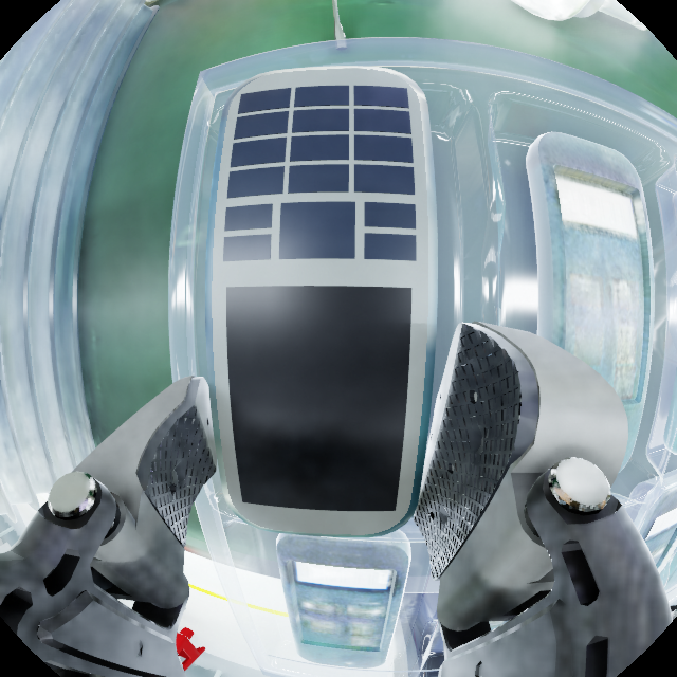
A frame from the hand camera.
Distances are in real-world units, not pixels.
[INFO] pixel x=316, y=567 to pixel x=168, y=216 dist: 6.2 inches
[INFO] Euclidean distance pixel x=227, y=266 to pixel x=74, y=426: 5.8 inches
[INFO] pixel x=168, y=216 minus pixel x=269, y=497 depth: 1.5 inches
[INFO] closer to camera (pixel x=316, y=567 vs pixel x=227, y=266): pixel x=227, y=266
[INFO] viewer distance to pixel x=116, y=86: 4.1 inches
[INFO] camera depth of pixel x=80, y=465: 1.5 inches
[INFO] camera range to pixel x=74, y=426: 4.6 inches
[INFO] est. distance pixel x=269, y=497 to pixel x=80, y=465: 1.8 inches
